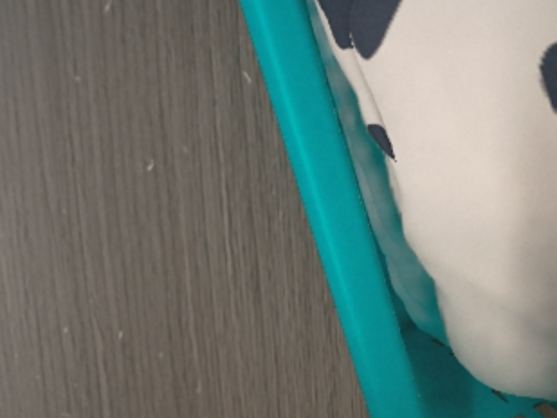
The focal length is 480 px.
What depth would a depth sensor at the camera report for pixel 65,390? Roughly is fine.
Answer: Pixel 65,390 sits about 0.20 m away.
What depth would a depth sensor at the camera report for pixel 182,303? Roughly is fine.
Answer: Pixel 182,303 sits about 0.21 m away.
What depth would a depth sensor at the camera report for pixel 523,345? Roughly is fine.
Answer: Pixel 523,345 sits about 0.13 m away.
What depth would a depth sensor at the camera report for pixel 456,352? Roughly is fine.
Answer: Pixel 456,352 sits about 0.15 m away.
What depth would a depth sensor at the camera report for pixel 426,314? Roughly is fine.
Answer: Pixel 426,314 sits about 0.18 m away.
What depth would a depth sensor at the camera report for pixel 482,98? Roughly is fine.
Answer: Pixel 482,98 sits about 0.11 m away.
how far away is pixel 543,235 from the camera in this shot
Roughly is fine.
Answer: Around 0.11 m.
